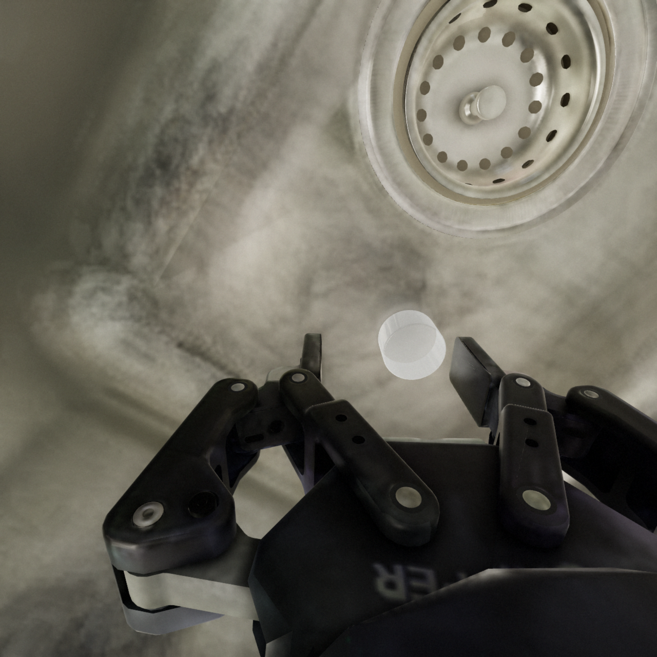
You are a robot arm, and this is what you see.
Input: The point at (233,76) is how far from the camera (meters)?
Output: 0.15 metres
Input: How far away from the viewer does the metal sink drain strainer near (491,92) sit (meters)?
Output: 0.16 metres
Input: Need depth of the point at (169,464) from the camera. (Unit: meters)
Output: 0.08 metres
Input: Distance of the point at (233,76) relative to the metal sink drain strainer near (491,92) (meters)?
Output: 0.11 metres
Input: I need to know which of the point at (154,629) and the point at (108,152) is farther from the camera.
Output: the point at (108,152)
